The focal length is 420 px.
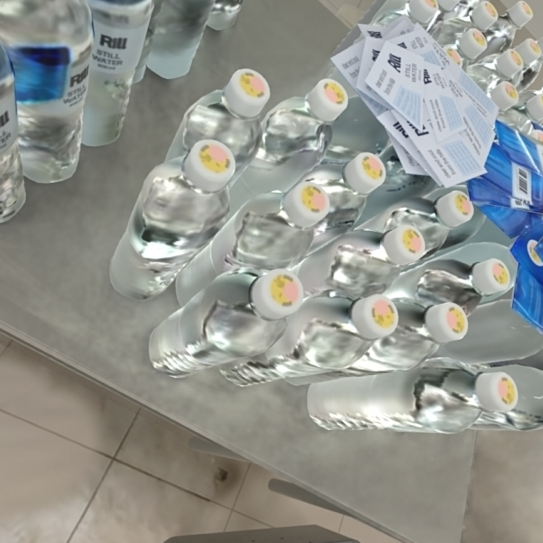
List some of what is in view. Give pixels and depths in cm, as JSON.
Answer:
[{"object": "unlabelled bottle", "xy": [199, 182], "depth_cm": 25.5}]

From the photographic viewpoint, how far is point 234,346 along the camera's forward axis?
27.9 centimetres

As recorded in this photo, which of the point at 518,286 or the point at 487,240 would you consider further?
the point at 487,240

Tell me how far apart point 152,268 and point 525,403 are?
1.152 ft

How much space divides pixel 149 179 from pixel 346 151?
199mm

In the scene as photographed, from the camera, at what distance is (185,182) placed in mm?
267

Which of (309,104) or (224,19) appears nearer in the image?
(309,104)

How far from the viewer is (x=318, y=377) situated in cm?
44.5

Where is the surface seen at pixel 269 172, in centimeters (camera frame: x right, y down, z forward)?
(-0.2, -8.7, 37.6)

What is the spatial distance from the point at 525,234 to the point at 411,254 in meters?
0.156

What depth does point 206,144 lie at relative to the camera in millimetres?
254

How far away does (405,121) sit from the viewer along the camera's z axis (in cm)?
31.8

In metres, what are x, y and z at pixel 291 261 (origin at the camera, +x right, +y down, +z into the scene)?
(0.015, -0.008, 0.314)

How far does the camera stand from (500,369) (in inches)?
16.25

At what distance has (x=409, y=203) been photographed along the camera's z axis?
1.257 feet

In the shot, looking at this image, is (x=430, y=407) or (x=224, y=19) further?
(x=224, y=19)

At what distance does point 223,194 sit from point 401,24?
24.3 cm

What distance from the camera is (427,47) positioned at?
0.368 m
